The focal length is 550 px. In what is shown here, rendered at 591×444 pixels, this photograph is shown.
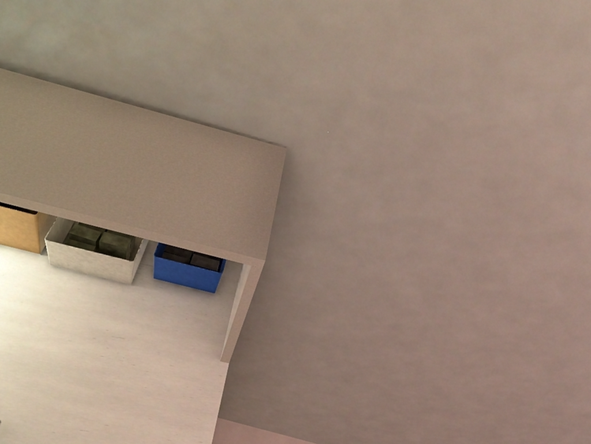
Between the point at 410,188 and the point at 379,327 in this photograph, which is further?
the point at 379,327

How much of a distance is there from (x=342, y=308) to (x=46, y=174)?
0.70 m

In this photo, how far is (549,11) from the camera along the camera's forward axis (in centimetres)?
71.2

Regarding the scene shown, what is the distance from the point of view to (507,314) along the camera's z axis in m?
1.15

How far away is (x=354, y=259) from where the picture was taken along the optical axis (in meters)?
1.10

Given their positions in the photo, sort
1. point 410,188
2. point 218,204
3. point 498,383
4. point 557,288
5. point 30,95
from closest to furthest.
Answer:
point 218,204 → point 30,95 → point 410,188 → point 557,288 → point 498,383

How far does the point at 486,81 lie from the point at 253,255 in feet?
1.38

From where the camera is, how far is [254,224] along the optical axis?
782mm

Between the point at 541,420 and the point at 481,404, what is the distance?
0.17 meters

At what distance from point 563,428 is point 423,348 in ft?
1.63

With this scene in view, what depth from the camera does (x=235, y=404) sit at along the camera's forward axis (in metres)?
1.62

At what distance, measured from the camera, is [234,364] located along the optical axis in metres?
1.46

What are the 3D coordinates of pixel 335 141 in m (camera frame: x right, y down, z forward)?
(0.067, -0.133, 0.905)

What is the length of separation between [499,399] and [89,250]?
1053 millimetres

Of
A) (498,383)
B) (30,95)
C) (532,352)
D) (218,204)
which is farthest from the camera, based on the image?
(498,383)

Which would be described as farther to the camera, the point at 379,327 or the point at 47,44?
the point at 379,327

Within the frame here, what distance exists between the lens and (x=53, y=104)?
841mm

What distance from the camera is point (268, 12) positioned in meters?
0.77

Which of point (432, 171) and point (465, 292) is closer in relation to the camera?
point (432, 171)

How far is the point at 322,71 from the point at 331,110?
0.07 meters

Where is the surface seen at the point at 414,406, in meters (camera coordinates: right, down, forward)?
(0.321, 0.495, 1.468)

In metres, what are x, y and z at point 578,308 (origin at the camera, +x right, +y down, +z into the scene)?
(0.571, 0.174, 1.102)

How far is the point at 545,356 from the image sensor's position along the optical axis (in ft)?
4.04
